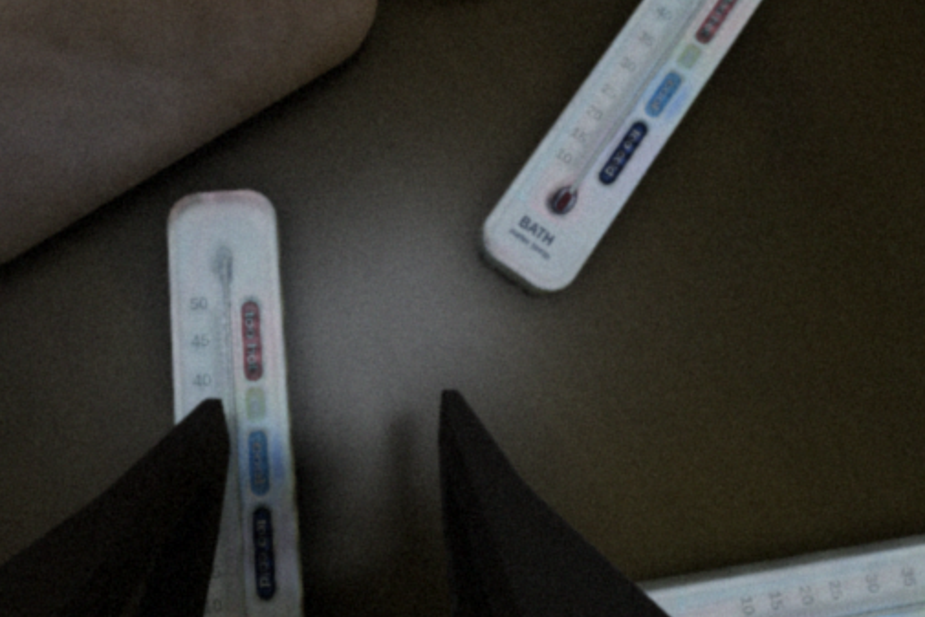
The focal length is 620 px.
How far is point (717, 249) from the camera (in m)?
0.19
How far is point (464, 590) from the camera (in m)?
0.10
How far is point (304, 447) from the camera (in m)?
0.17
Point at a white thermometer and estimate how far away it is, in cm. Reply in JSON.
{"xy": [546, 235], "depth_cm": 17.5}
